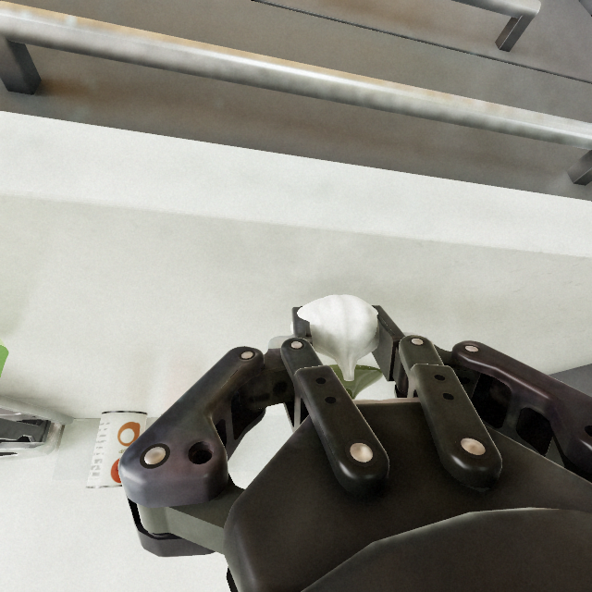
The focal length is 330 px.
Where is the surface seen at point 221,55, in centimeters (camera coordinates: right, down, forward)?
(-3.2, -10.4, 14.2)

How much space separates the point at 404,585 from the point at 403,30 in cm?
34.0

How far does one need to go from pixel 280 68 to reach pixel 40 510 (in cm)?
76.5

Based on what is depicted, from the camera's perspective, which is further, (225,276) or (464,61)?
(464,61)

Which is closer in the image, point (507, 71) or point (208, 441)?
point (208, 441)

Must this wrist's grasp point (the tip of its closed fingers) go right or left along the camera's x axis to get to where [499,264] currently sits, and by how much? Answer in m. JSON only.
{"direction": "right", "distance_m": 0.080}

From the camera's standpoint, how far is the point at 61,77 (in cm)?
16.1

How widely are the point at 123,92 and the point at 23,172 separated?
7.8 cm

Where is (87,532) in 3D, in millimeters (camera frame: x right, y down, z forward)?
(-359, 407, 566)

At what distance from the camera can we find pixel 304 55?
21.5 centimetres

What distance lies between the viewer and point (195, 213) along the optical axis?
4.85 inches

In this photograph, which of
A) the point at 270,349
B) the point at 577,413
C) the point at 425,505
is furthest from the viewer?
the point at 270,349

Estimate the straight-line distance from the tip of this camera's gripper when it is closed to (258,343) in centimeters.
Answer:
10.4

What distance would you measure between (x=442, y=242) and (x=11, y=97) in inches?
8.05

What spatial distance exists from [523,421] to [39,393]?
0.495m

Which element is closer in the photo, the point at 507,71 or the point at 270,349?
the point at 270,349

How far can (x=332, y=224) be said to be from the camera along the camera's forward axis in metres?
0.134

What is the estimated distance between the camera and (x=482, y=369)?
0.382ft

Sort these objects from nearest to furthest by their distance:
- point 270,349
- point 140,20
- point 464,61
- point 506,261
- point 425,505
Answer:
point 425,505
point 270,349
point 506,261
point 140,20
point 464,61

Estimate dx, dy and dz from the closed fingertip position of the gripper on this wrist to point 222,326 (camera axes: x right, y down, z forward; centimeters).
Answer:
(-7.1, 0.6, 5.2)

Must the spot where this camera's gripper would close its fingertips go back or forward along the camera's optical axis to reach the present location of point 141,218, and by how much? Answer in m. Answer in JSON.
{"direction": "back", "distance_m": 0.049}

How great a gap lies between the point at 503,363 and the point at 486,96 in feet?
0.735

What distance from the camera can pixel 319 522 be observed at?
65mm

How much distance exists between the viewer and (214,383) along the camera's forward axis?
103mm

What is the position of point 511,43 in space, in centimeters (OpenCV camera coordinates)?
(18.4, -21.6, 28.0)

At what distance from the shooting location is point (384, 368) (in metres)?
0.148

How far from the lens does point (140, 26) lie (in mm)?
192
